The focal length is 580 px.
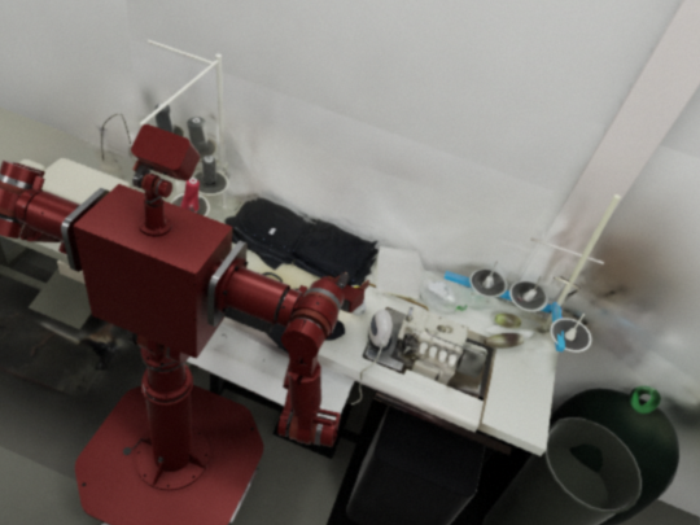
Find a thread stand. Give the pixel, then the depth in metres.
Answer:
(488, 287), 1.916 metres

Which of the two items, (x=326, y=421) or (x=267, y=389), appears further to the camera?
(x=267, y=389)

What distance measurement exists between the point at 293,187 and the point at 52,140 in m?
0.965

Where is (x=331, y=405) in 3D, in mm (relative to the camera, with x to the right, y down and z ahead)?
(-57, 431, 1746)

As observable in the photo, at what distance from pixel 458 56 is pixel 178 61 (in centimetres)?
92.9

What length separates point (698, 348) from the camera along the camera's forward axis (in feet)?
6.378

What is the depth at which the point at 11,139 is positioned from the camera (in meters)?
2.177

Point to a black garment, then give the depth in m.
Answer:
(280, 215), 2.065 m

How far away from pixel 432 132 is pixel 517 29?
1.248 feet

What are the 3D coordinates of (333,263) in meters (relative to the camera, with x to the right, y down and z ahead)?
(-0.055, 0.005, 1.953)

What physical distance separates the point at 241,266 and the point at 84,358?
5.024 feet

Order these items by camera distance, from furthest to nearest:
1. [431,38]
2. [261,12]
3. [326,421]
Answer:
[261,12]
[431,38]
[326,421]

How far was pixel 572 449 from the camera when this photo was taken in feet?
6.635

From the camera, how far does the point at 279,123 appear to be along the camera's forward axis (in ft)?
6.398

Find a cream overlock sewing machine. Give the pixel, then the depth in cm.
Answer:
[441,335], 174.7 cm

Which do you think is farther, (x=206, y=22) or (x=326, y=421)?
(x=206, y=22)

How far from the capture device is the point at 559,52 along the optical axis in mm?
1515

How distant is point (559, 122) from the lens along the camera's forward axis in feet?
5.343

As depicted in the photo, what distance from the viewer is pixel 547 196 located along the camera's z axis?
1.782m

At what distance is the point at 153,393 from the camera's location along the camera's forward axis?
63.51 inches
